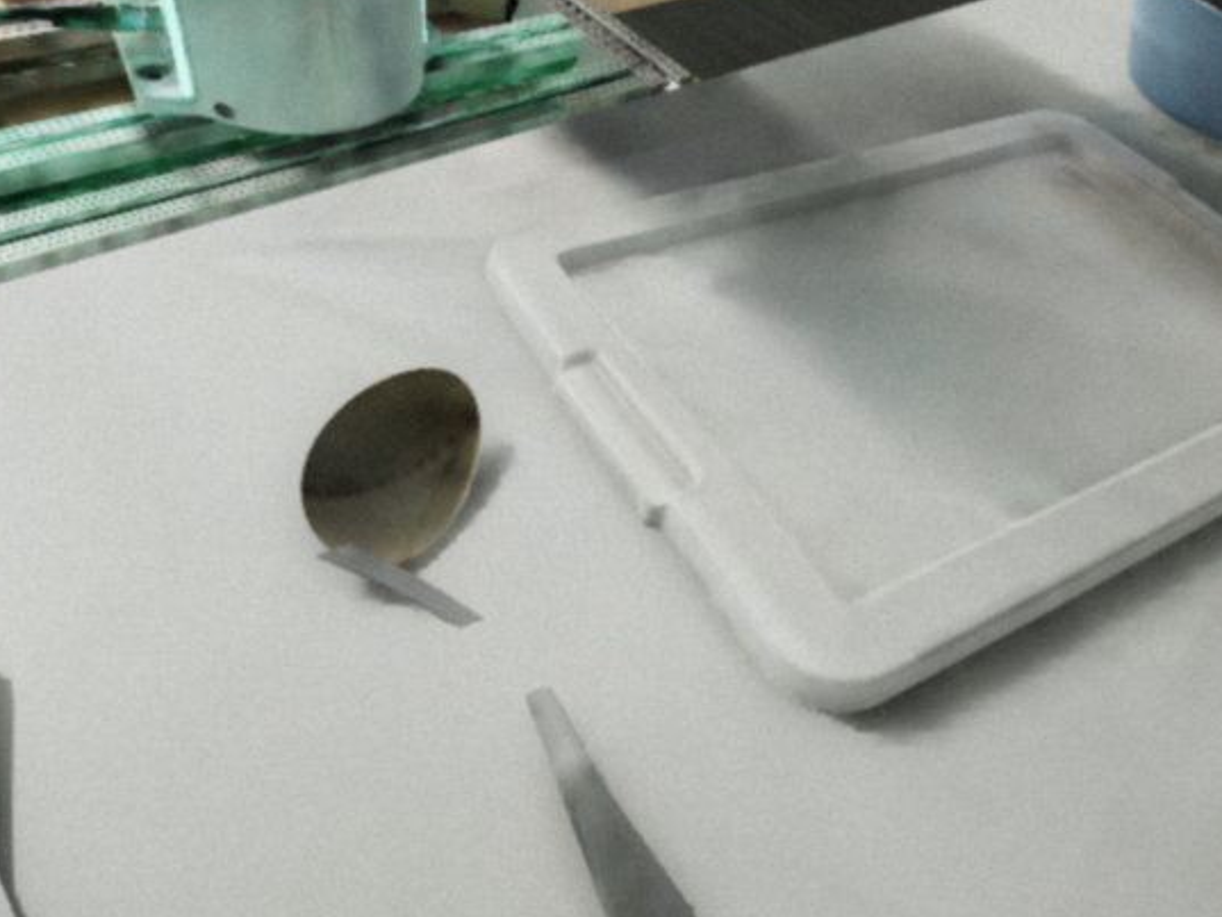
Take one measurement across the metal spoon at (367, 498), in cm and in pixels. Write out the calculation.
Actual size ≈ 4.7 cm
Opposite edges: (300, 499), (466, 498)
Size in pixels = √((466 - 300)² + (499 - 498)²) = 166 px
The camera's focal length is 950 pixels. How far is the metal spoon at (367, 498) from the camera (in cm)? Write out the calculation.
Distance from the camera = focal length · actual size / size in pixels = 950 · 4.7 / 166 = 26.9 cm
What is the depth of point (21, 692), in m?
0.22
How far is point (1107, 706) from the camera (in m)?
0.26
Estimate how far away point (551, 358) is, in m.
0.32
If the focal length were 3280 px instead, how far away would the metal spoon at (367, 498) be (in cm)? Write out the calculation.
Distance from the camera = focal length · actual size / size in pixels = 3280 · 4.7 / 166 = 92.9 cm
